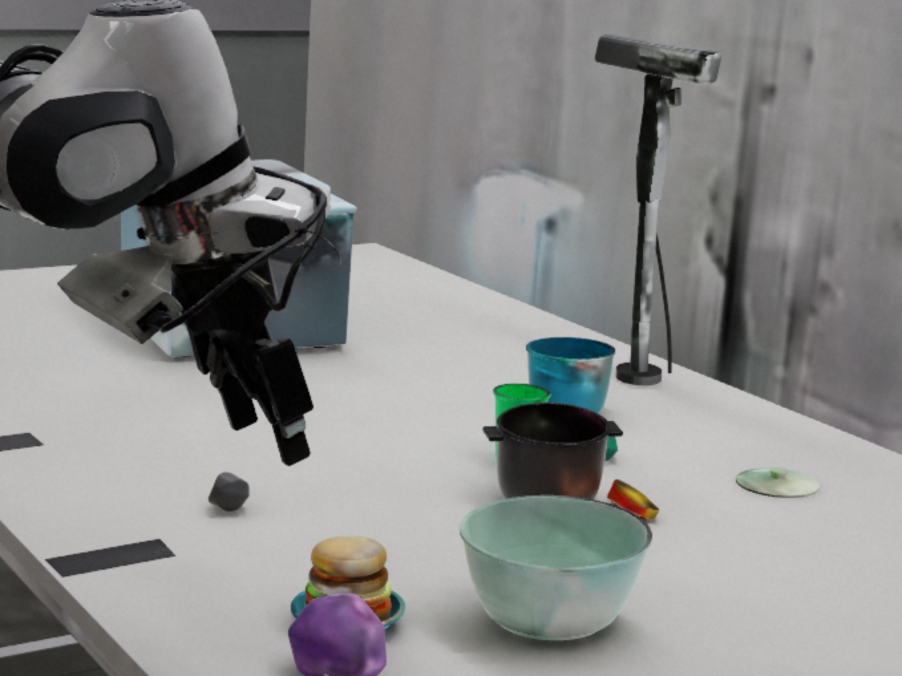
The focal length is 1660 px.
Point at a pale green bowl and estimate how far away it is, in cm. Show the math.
Location: (567, 586)
Opposite edges: (469, 567), (641, 567)
Size in the image = 641 - 469 = 172 px
Real size: about 14.2 cm
Depth = focal length * real size / size in the image = 1660 * 14.2 / 172 = 137.0 cm
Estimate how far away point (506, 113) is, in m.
2.69
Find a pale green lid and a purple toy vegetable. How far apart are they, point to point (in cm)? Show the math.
Pale green lid: pixel (755, 481), depth: about 179.0 cm
Purple toy vegetable: pixel (344, 630), depth: about 126.1 cm
Offset across the image: about 37.7 cm
Depth offset = 179.0 - 126.1 = 52.9 cm
Distance = sqrt(offset across the image^2 + depth offset^2) = sqrt(37.7^2 + 52.9^2) = 65.0 cm
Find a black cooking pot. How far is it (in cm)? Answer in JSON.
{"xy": [545, 434], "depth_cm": 175.3}
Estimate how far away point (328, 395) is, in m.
2.03
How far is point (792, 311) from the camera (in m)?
2.24
